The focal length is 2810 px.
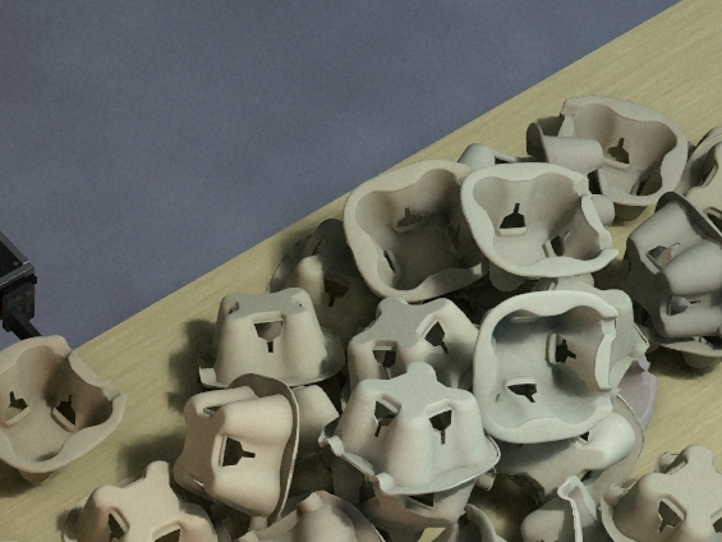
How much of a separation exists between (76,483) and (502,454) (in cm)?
30.9

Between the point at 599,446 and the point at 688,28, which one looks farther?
the point at 688,28

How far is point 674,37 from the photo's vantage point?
239.2 centimetres

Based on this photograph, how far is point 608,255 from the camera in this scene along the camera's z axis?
2.031 metres

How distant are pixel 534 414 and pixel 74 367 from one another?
1.117 feet

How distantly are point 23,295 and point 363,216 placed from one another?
0.261 m

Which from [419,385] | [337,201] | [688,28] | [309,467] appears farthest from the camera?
[688,28]

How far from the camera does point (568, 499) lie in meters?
1.951

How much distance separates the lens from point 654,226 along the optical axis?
2094 mm

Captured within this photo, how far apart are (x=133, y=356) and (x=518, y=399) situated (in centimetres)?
31.6

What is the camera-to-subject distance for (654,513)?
6.469ft

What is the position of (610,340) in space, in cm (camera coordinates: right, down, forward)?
(17.2, 4.8, 194.7)

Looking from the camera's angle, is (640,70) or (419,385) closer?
(419,385)

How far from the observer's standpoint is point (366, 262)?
2.078 meters

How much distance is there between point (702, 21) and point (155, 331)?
58.8 cm

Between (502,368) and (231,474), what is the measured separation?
0.675 ft

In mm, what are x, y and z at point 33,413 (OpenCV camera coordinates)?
(-240, 105, 2060)

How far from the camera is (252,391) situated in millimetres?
1989

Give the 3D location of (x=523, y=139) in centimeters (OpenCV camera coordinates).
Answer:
(13.2, -10.7, 229.6)

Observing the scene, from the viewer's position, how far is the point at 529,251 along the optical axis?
6.818 feet

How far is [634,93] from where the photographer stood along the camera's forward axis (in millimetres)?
2344

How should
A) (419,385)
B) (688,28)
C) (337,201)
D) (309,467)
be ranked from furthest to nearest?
1. (688,28)
2. (337,201)
3. (309,467)
4. (419,385)

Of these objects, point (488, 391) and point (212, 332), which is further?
point (212, 332)
